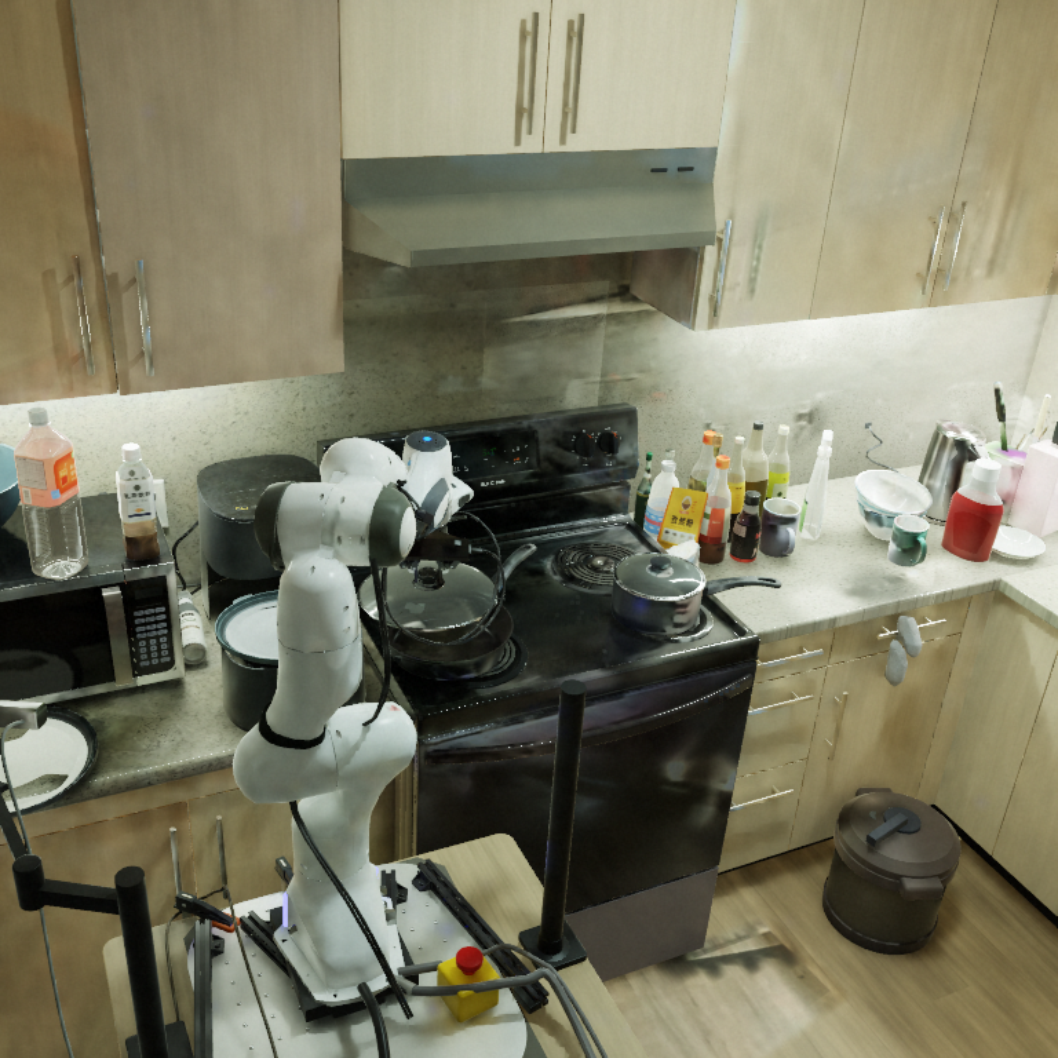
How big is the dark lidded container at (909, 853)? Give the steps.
True size ~ 39.1 cm
Edges: (859, 946), (914, 797)
Apparent size = sqrt((914 - 859)**2 + (946 - 797)**2) = 159 px
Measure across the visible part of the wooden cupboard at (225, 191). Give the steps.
True size ~ 39.8 cm
Edges: (96, 197), (339, 187)
Apparent size = sqrt((339 - 96)**2 + (197 - 187)**2) = 243 px
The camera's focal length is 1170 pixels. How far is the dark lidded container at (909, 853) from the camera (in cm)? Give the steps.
Distance from the camera = focal length * true size / apparent size = 1170 * 39.1 / 159 = 287.7 cm
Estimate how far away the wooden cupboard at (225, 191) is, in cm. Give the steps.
Distance from the camera = focal length * true size / apparent size = 1170 * 39.8 / 243 = 191.6 cm
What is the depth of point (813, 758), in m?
2.903
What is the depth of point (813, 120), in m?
2.381
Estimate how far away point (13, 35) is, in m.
1.731
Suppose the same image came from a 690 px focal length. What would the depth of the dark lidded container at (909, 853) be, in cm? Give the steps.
Distance from the camera = focal length * true size / apparent size = 690 * 39.1 / 159 = 169.7 cm
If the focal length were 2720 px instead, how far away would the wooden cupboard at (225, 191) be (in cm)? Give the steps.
Distance from the camera = focal length * true size / apparent size = 2720 * 39.8 / 243 = 445.5 cm
